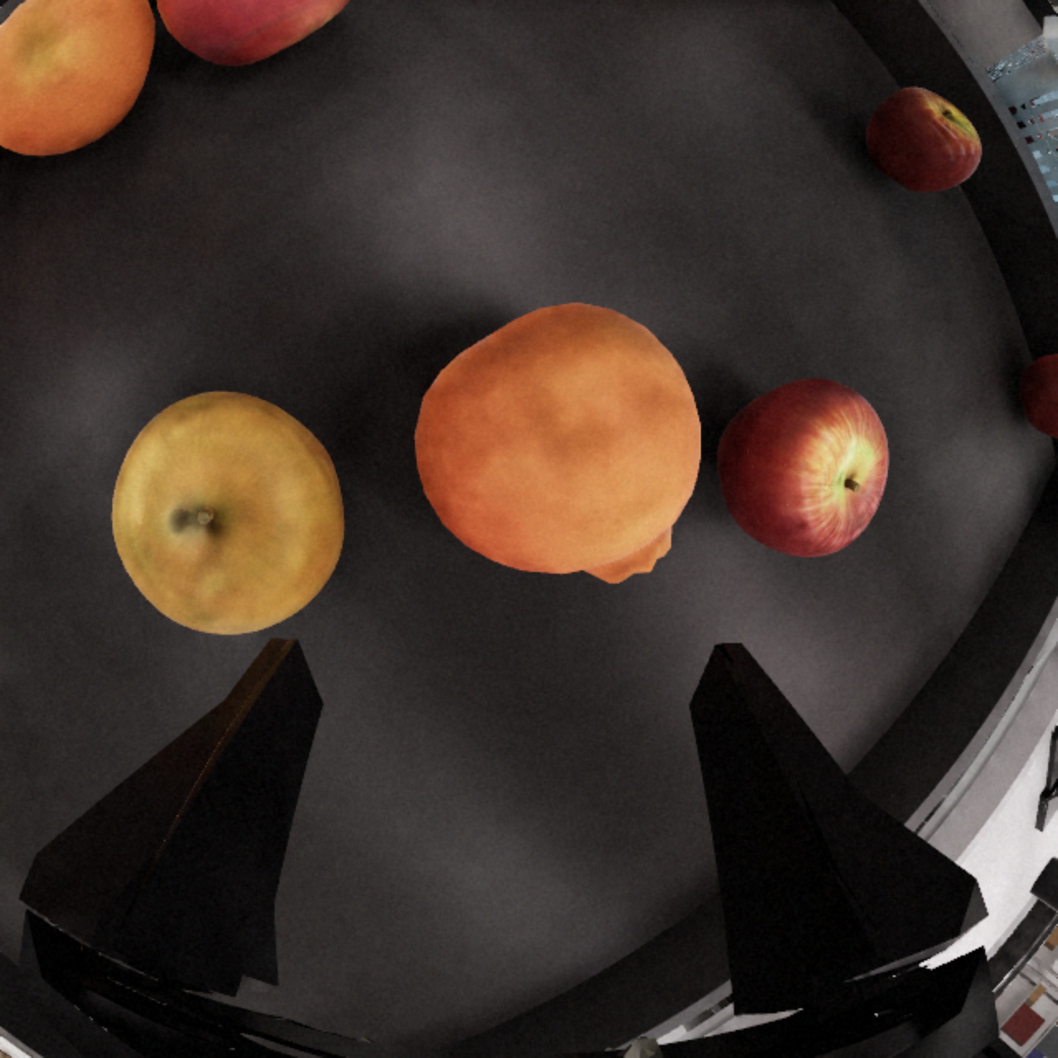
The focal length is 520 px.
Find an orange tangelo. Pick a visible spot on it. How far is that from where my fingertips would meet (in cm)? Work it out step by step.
Where the fingertips would meet: pixel (502, 679), depth ≈ 10.5 cm
Orange tangelo: pixel (548, 442), depth ≈ 13.7 cm
Ahead = object depth − fingertip depth = 13.7 − 10.5 = 3.2 cm
Right of the fingertips ≈ 1.1 cm
Down from the fingertips ≈ -5.4 cm
Straight-line distance = √(ahead² + right² + down²) = √(3.2² + 1.1² + (-5.4)²) = 6.4 cm
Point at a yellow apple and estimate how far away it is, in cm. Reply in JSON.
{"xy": [199, 531], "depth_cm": 13.8}
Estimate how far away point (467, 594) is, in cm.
23.0
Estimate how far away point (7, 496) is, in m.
0.170
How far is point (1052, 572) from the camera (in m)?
0.282
